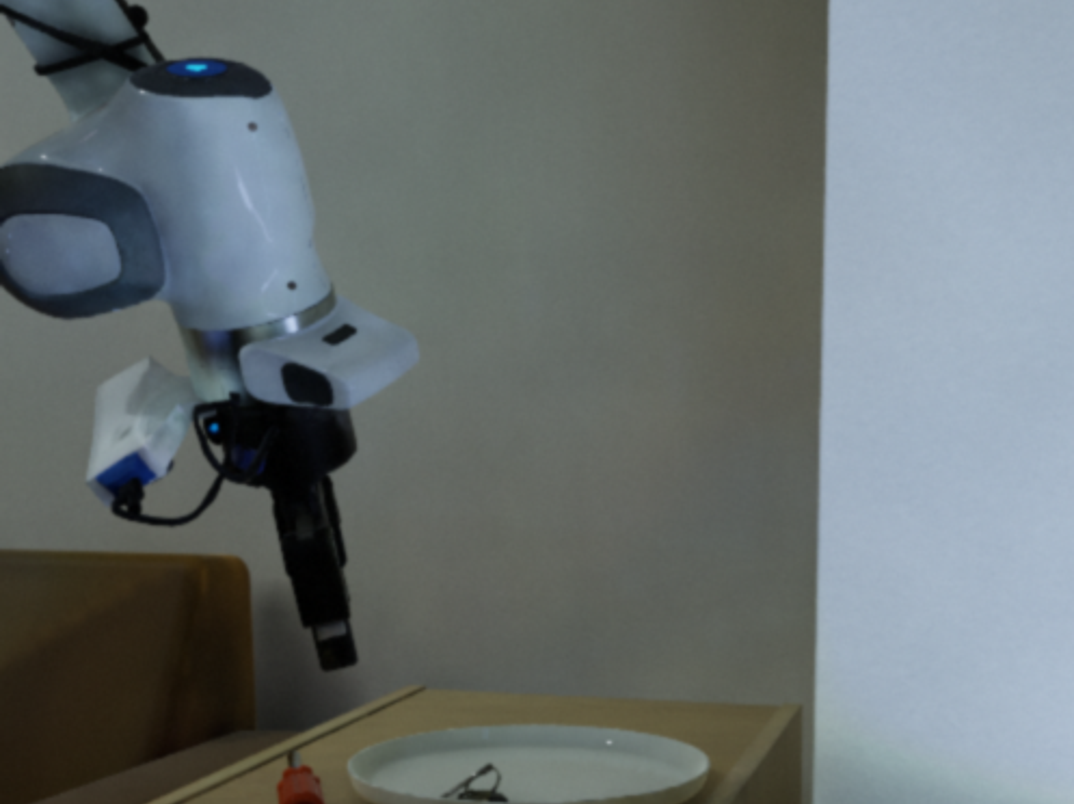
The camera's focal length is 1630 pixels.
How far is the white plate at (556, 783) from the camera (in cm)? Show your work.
Physical size: about 26.0 cm
Opposite edges: (350, 774), (706, 774)
Size in the image = 706 - 350 = 356 px
Depth = focal length * physical size / size in the image = 1630 * 26.0 / 356 = 119.0 cm
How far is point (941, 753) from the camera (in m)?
0.757
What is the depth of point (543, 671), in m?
1.785
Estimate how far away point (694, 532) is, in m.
1.755
